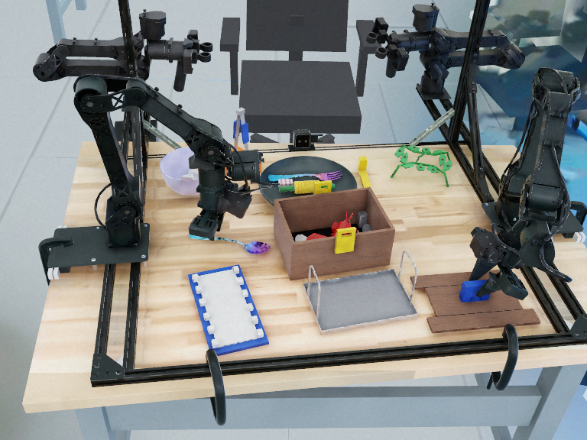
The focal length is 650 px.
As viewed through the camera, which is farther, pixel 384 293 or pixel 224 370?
pixel 384 293

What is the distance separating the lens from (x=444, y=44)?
1.935 metres

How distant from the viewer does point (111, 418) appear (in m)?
1.508

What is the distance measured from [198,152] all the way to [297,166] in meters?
0.468

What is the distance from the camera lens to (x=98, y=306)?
4.446ft

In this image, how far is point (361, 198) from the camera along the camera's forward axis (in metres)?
1.538

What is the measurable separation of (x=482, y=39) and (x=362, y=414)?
116.5 centimetres

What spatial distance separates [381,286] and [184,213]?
518 mm

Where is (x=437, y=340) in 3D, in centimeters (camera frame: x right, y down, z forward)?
(29.0, 24.2, 131.5)

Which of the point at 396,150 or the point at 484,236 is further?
the point at 396,150

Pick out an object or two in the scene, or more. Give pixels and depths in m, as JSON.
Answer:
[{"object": "grey rectangular tray", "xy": [368, 309], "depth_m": 1.369}, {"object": "bar", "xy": [363, 168], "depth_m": 1.750}, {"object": "box", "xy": [368, 220], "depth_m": 1.553}, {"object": "blue white rectangular tray", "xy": [225, 297], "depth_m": 1.372}, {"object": "green plant", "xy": [436, 153], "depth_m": 1.778}]

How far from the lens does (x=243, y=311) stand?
134.3 cm

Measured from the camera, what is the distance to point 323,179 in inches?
67.57

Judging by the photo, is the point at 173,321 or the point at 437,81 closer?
the point at 173,321

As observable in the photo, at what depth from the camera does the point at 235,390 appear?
122.3 cm

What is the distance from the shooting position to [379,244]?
1431 mm

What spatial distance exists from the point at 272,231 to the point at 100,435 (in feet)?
2.025

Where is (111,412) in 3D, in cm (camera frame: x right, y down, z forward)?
(-41.6, 44.0, 149.3)
